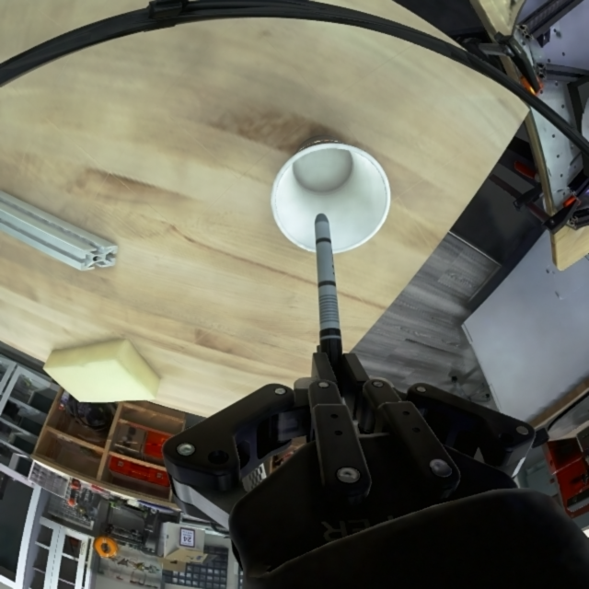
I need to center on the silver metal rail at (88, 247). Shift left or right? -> Left.
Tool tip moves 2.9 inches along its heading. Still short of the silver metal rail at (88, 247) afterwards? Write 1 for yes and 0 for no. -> 1
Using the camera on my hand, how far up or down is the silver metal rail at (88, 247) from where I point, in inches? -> Up by 2.8 inches.
